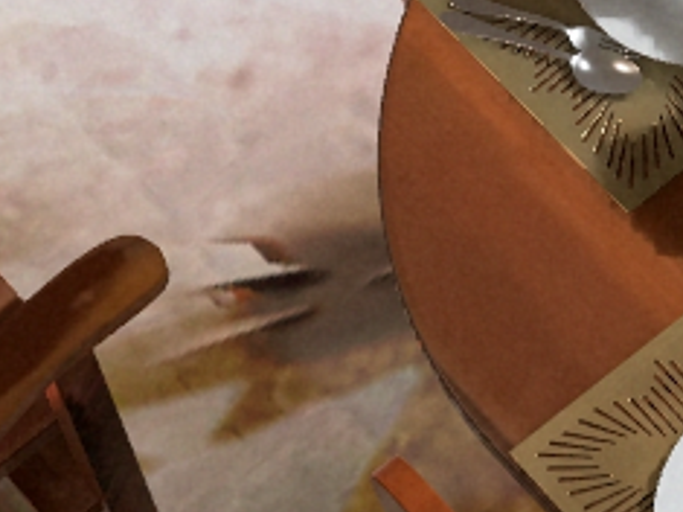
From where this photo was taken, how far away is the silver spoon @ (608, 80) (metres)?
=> Around 4.62 meters
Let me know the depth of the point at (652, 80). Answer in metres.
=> Around 4.62 meters
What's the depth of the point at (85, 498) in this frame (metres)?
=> Around 5.14 meters
